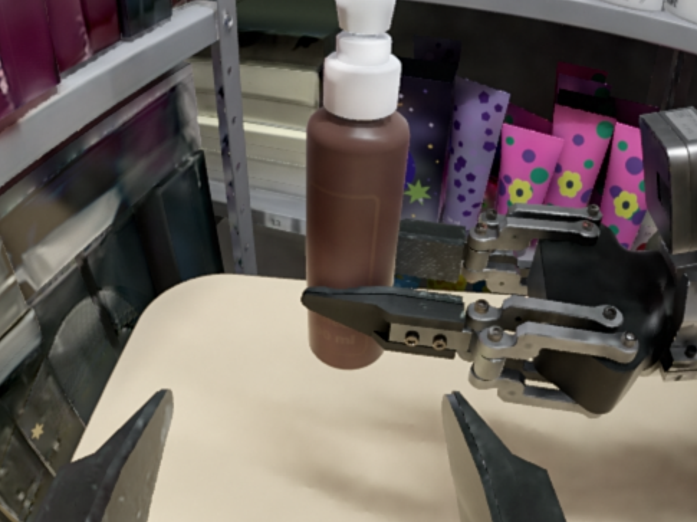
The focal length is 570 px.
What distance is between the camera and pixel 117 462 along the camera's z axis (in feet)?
0.302

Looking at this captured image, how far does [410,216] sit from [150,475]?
70.5 centimetres

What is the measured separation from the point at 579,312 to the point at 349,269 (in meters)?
0.082

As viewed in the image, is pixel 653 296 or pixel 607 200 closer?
pixel 653 296

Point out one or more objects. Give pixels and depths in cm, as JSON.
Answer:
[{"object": "pump bottle", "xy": [344, 163], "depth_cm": 17.3}]

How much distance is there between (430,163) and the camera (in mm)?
731

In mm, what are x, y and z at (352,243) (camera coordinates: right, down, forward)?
(1, -6, 193)

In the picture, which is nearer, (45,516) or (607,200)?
(45,516)

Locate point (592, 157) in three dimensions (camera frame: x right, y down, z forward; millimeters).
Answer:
(301, -124, 644)

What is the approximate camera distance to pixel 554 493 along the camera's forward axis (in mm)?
87

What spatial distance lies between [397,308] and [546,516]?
117 mm

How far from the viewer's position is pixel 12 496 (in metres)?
0.370

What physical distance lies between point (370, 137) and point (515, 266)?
0.104 m

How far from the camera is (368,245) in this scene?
0.195 m

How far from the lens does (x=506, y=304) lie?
188 millimetres

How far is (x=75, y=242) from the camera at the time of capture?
398mm

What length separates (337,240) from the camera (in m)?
0.194

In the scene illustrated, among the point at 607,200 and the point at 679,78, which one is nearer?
the point at 607,200
